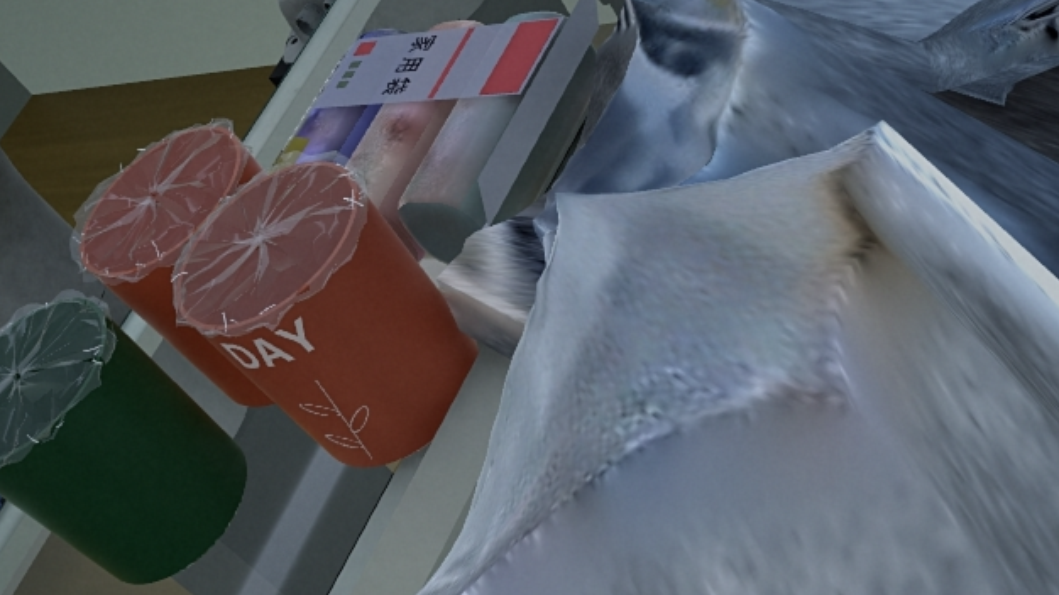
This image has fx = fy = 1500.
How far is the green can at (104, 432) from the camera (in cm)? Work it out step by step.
Real size ~ 7.3 cm
Endpoints: (22, 510), (167, 375)
Apparent size = sqrt((167 - 22)**2 + (510 - 375)**2) = 198 px
Depth = focal length * real size / apparent size = 1500 * 7.3 / 198 = 55.3 cm
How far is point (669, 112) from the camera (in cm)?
43.9
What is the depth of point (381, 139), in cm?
61.9
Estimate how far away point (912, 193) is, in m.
0.335
